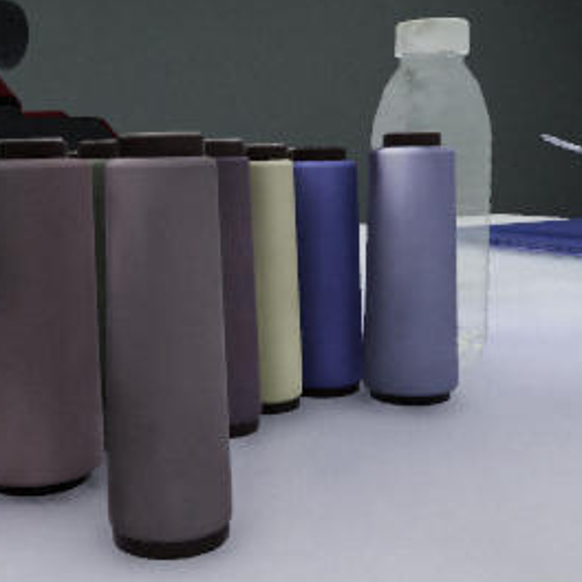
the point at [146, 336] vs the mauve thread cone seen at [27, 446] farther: mauve thread cone seen at [27, 446]
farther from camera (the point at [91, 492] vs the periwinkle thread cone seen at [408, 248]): periwinkle thread cone seen at [408, 248]
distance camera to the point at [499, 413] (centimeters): 42.9
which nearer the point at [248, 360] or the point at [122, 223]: point at [122, 223]
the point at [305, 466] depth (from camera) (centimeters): 35.9
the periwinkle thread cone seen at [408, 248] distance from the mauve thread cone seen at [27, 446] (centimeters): 19.6
